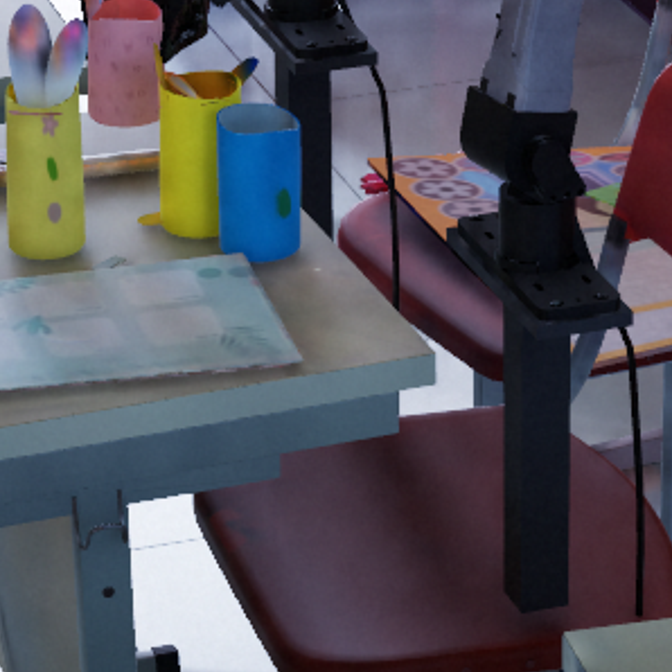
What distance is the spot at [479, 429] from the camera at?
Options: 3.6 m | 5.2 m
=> 3.6 m
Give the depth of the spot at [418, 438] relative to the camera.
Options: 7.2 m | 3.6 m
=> 3.6 m
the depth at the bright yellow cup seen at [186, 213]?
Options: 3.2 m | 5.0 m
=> 3.2 m
